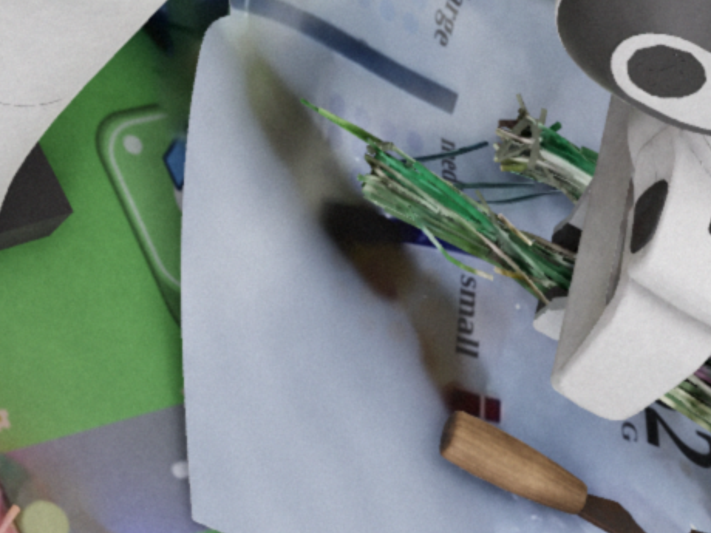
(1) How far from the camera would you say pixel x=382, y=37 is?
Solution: 1.70 m.
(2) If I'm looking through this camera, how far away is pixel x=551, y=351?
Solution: 1.72 m.
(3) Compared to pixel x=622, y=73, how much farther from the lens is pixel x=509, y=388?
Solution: 0.30 m.
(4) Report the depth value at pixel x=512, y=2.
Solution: 1.78 m.
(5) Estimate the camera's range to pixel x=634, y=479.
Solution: 1.70 m.
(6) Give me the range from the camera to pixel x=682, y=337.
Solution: 1.48 m.
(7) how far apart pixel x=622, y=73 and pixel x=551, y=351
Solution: 0.34 m.
